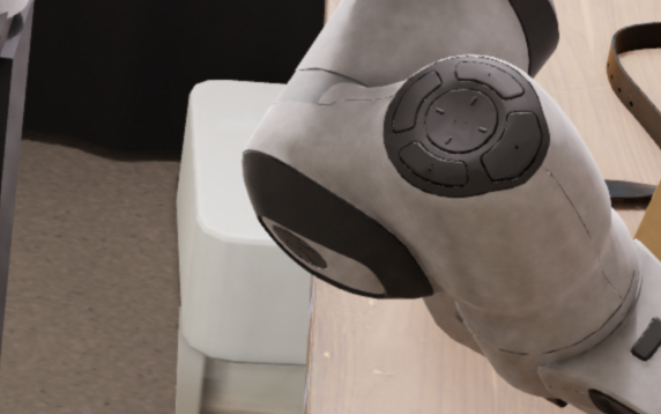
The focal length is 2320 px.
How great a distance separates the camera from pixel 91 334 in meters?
3.102

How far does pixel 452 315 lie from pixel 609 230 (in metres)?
0.168

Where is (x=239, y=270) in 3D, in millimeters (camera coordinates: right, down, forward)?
(-118, 82, 3022)

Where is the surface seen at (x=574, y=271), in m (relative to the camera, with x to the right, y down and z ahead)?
(0.108, 0.028, 1.027)

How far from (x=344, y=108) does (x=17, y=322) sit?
2114 millimetres

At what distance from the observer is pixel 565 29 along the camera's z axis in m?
1.928

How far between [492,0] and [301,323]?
2.006m

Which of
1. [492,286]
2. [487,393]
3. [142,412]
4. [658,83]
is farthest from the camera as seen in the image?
[142,412]

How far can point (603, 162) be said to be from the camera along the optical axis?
1696 millimetres

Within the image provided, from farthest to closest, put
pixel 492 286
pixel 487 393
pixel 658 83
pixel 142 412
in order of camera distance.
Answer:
pixel 142 412, pixel 658 83, pixel 487 393, pixel 492 286

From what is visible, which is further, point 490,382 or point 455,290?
point 490,382

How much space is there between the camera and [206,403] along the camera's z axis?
2976mm

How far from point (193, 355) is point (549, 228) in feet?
6.910

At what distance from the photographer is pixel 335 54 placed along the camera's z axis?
1076 mm

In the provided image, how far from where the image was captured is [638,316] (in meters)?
1.077

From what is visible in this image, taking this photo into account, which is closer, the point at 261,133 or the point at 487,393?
the point at 261,133

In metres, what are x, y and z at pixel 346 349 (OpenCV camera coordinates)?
(0.009, 0.086, 1.393)

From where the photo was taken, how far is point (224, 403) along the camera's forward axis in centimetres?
298.3

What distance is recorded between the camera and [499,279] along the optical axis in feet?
3.333

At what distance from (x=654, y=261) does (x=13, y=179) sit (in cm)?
88.4

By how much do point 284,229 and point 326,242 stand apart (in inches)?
1.27

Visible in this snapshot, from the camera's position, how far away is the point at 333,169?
1038 mm

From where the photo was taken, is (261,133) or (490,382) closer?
(261,133)
